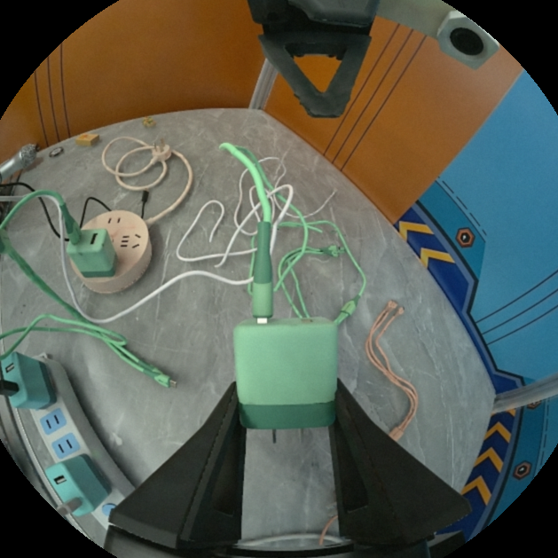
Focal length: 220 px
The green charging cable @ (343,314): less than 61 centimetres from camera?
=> Yep
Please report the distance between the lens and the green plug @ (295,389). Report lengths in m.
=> Approximately 0.077 metres.
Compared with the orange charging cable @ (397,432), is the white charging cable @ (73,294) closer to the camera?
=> Yep
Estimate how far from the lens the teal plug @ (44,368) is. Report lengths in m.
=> Around 0.104 metres.
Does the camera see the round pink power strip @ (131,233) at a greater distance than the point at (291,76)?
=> Yep
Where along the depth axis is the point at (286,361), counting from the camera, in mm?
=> Around 77 millimetres.
